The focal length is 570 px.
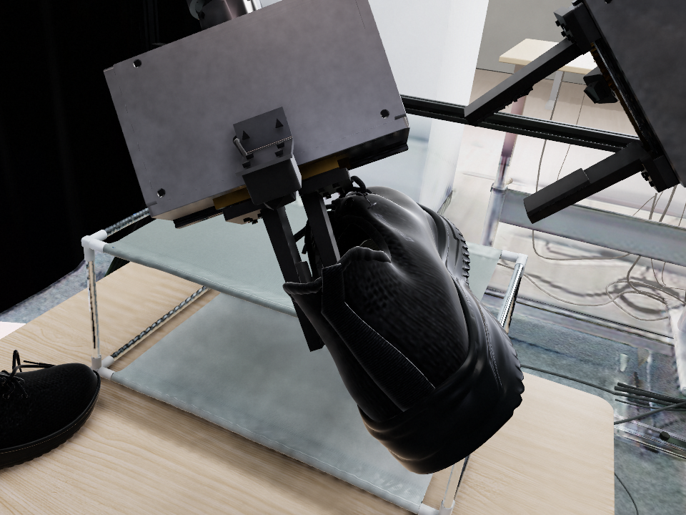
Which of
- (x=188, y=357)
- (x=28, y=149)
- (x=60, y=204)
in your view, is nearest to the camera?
(x=188, y=357)

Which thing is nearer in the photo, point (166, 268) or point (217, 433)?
point (166, 268)

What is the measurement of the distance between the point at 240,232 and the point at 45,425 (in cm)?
30.6

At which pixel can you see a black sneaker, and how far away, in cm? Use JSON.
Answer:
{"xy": [422, 311], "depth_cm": 26.6}

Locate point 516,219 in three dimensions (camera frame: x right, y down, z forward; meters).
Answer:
(0.638, -0.138, 2.111)

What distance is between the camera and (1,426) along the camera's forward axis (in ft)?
1.874

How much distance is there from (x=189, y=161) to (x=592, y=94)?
29.3 cm

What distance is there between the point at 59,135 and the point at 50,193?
19.2 cm

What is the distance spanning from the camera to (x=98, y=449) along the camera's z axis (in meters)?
0.628

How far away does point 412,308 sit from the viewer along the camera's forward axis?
265 mm

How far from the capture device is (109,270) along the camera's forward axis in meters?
1.855

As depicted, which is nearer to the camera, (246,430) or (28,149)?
(246,430)

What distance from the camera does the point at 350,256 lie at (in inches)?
9.61

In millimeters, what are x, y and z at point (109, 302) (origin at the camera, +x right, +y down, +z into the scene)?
(-365, 70, 877)

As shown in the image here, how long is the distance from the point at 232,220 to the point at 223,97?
6.4cm

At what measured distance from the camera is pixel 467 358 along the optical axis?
0.268m

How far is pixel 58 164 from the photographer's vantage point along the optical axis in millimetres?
1833

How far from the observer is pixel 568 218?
2.032 meters
